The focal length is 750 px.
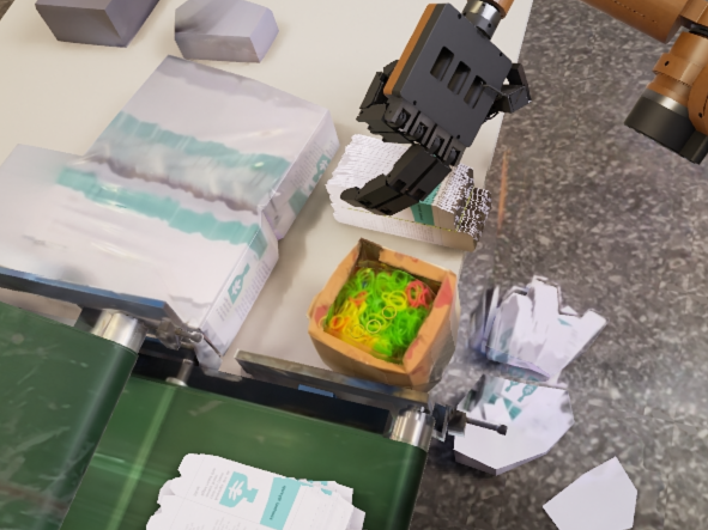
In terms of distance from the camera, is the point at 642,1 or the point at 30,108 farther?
the point at 30,108

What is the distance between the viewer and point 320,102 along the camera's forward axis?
1.238m

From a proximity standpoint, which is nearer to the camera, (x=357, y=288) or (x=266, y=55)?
(x=357, y=288)

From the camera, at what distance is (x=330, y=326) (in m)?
0.940

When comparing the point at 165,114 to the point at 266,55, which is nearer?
the point at 165,114

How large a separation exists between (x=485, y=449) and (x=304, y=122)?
765mm

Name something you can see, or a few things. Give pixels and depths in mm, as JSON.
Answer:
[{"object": "pale grey block", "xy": [201, 16], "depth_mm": 1313}]

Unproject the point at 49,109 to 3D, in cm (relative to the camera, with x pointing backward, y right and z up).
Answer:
(-134.5, -54.5, 27.9)

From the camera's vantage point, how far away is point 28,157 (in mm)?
1163

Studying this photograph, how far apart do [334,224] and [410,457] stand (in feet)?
1.295

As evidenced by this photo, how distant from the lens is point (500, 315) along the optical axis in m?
1.612

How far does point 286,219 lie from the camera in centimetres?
110.5

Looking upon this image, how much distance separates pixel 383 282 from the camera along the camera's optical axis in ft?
3.153

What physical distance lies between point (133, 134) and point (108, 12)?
1.065ft

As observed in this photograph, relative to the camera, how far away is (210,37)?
1.288 metres

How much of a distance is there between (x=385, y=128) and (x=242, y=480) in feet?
1.403

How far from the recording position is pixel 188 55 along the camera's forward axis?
1.339 meters

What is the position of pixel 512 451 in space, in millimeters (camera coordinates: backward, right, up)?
(-1481, 315, -372)
